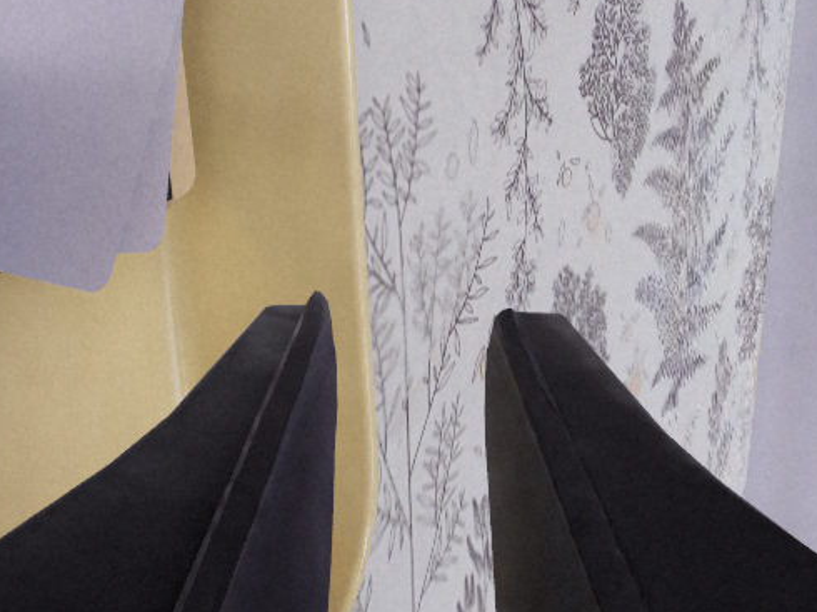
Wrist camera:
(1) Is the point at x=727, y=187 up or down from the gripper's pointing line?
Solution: Shift down.
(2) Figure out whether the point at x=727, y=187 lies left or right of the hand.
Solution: Right, that's it.
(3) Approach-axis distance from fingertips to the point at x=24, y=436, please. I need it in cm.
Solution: 8.6 centimeters.
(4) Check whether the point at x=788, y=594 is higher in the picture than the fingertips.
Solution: No.
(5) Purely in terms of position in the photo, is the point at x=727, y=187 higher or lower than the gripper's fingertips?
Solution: The point at x=727, y=187 is higher in the photo.
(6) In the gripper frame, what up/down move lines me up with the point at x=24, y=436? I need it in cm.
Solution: Shift 3.6 centimeters down.
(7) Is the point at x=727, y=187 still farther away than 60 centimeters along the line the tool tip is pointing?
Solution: No.
